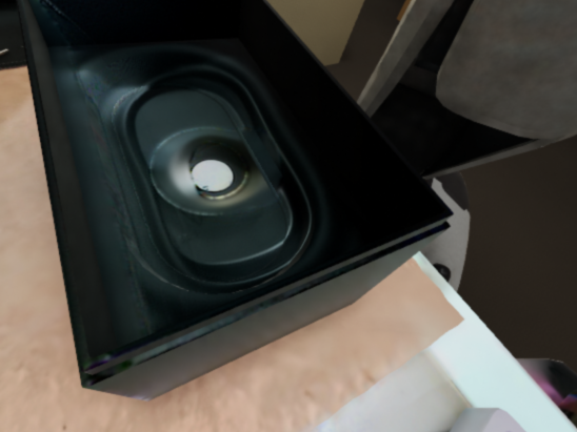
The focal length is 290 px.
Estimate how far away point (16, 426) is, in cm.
11.5
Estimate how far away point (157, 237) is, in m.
0.126
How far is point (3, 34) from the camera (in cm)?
22.7
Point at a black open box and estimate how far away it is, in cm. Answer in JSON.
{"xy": [269, 227], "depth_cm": 13.7}
